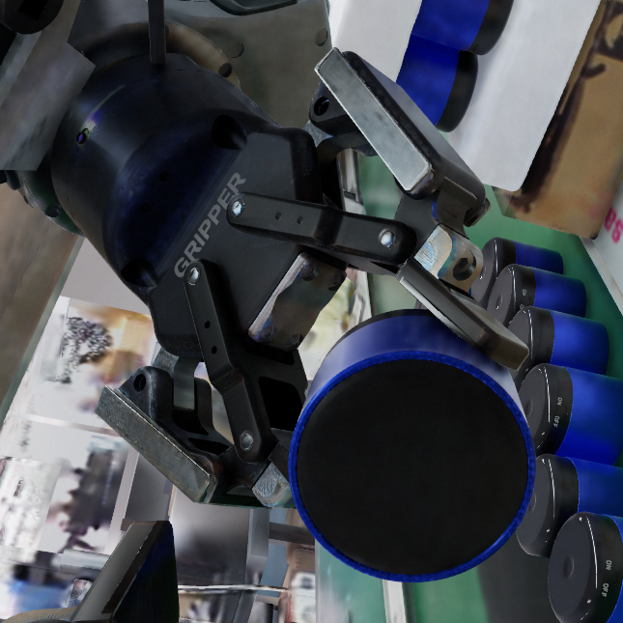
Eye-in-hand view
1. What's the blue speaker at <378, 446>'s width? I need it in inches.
2.4 inches, roughly.
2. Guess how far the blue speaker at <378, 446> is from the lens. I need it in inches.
9.1 inches or so.
